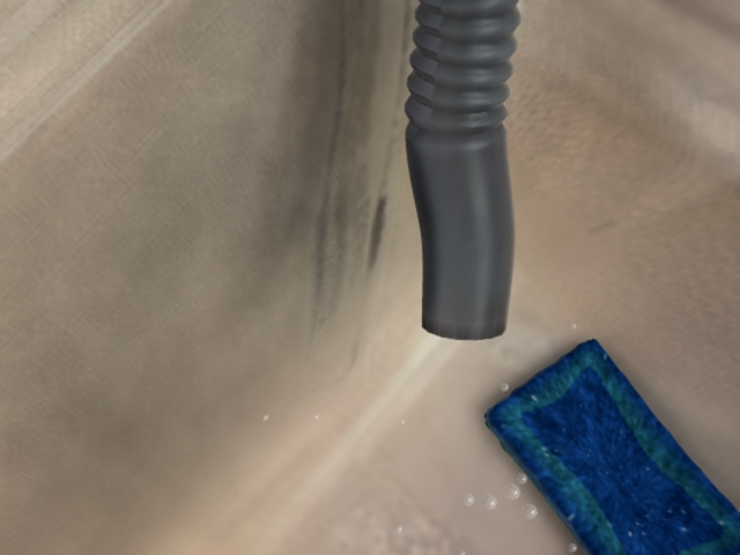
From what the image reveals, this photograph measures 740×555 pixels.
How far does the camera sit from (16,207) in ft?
0.513

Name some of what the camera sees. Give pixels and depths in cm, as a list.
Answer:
- grey drain hose (464, 118): 17.5 cm

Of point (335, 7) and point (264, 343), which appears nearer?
point (335, 7)

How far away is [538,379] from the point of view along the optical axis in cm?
35.5

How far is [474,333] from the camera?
0.635ft

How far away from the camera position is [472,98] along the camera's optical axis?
0.565 ft

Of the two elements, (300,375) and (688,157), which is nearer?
(688,157)

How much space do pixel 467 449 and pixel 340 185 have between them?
0.173m

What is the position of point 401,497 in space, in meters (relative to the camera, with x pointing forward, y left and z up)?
(0.368, -0.015, -0.106)

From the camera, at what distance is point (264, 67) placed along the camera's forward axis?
0.614 feet

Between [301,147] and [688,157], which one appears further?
[688,157]

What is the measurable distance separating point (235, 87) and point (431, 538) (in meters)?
0.254

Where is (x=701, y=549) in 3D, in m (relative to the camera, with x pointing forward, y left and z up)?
(0.323, -0.140, -0.115)

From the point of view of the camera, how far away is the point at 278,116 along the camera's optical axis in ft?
0.667

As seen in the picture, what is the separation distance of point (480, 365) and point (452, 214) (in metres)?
0.201

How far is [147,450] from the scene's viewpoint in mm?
262

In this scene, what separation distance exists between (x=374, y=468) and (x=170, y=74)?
0.252 meters

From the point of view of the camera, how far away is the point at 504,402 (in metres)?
0.355
